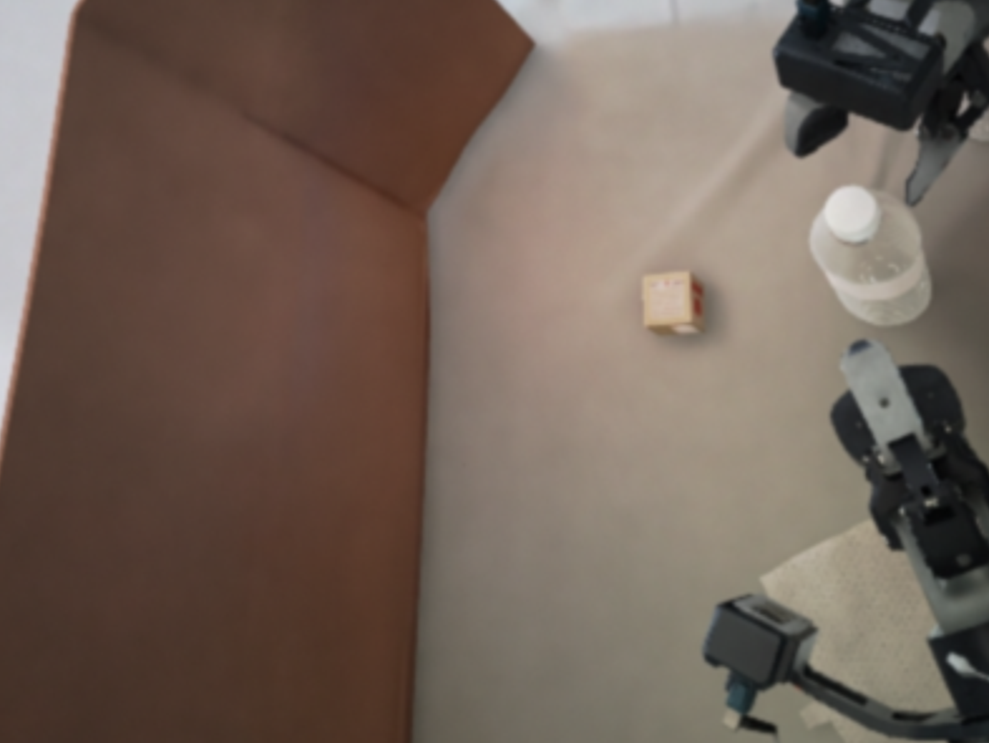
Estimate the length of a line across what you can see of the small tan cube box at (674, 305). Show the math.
True span ≈ 5.5 cm
Edge pixels: (674, 272), (674, 334)
Span in the image = 334 - 272 = 62 px
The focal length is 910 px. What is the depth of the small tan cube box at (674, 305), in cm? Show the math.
Depth = focal length * true span / span in the image = 910 * 5.5 / 62 = 80.7 cm
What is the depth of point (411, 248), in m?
0.907
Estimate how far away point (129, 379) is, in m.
0.577
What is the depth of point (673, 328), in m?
0.787
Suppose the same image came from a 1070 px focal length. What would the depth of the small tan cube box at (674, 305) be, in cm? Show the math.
Depth = focal length * true span / span in the image = 1070 * 5.5 / 62 = 94.9 cm
